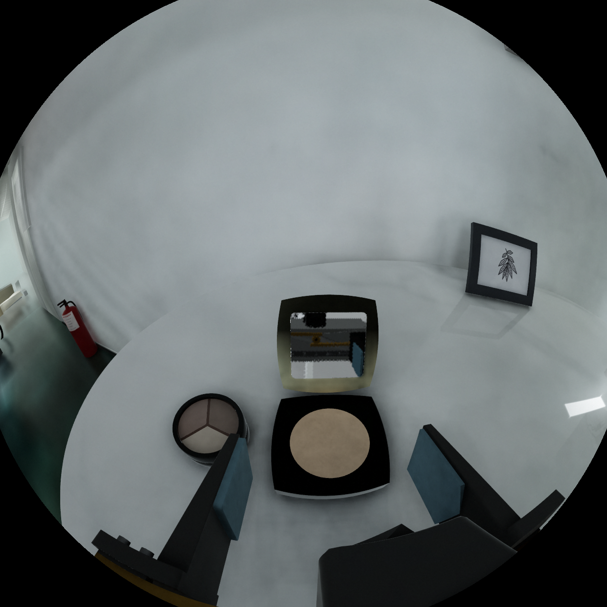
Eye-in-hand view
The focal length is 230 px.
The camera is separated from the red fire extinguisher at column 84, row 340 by 101cm.
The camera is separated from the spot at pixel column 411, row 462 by 8cm.
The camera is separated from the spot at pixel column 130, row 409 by 14cm.
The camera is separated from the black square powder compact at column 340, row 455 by 11cm.
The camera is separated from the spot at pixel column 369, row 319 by 14cm.
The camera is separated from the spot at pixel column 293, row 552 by 7cm.
